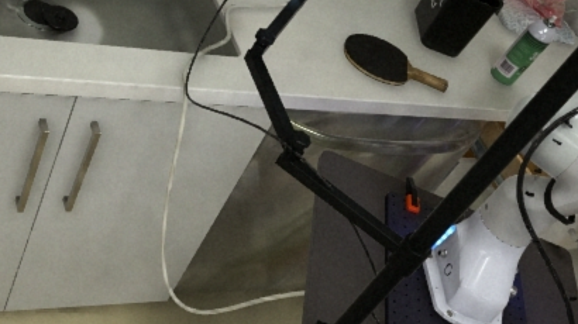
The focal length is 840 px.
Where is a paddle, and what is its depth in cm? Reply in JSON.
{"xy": [379, 51], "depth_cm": 189.4}
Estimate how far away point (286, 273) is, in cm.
235.9
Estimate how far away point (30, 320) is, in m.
2.162
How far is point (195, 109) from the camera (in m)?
1.641
